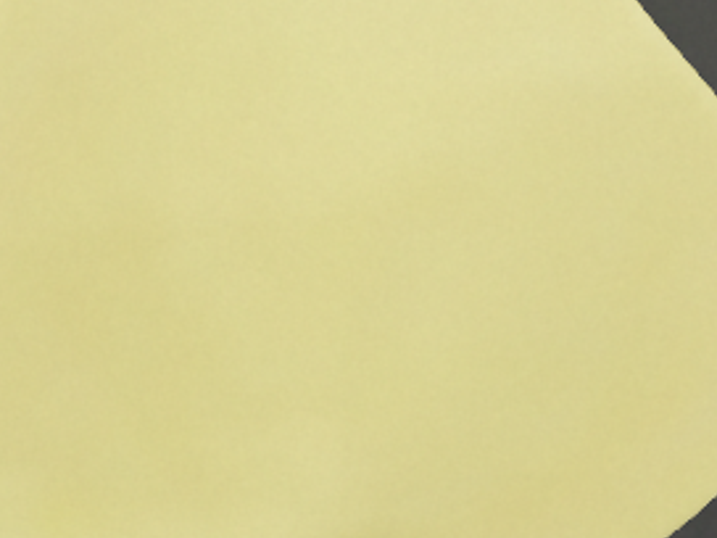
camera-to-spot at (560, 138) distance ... 4.6 inches.
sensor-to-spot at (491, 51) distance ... 4.4 inches.
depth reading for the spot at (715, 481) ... 5.5 inches.
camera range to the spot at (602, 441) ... 5.2 inches.
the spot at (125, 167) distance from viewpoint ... 4.0 inches.
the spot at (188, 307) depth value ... 4.3 inches.
